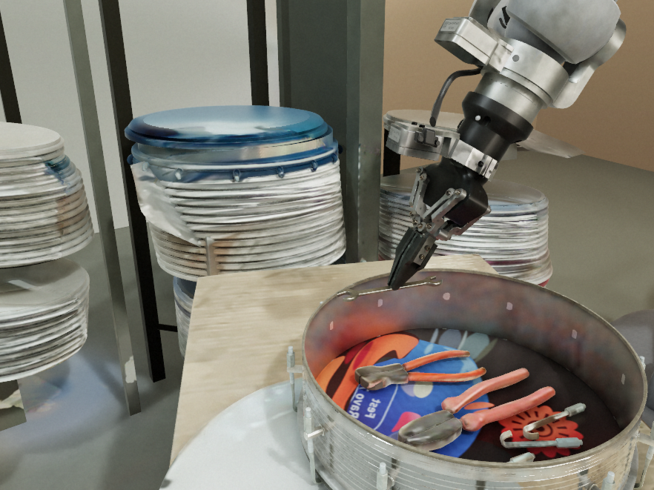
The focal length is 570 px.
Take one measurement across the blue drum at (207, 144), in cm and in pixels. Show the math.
Physical size ≈ 35.3 cm
Edges: (130, 149), (332, 136)
Size in the image = sqrt((332 - 130)^2 + (149 - 136)^2) = 202 px
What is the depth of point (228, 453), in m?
0.523
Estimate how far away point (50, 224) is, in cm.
101.0
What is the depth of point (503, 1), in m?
0.654
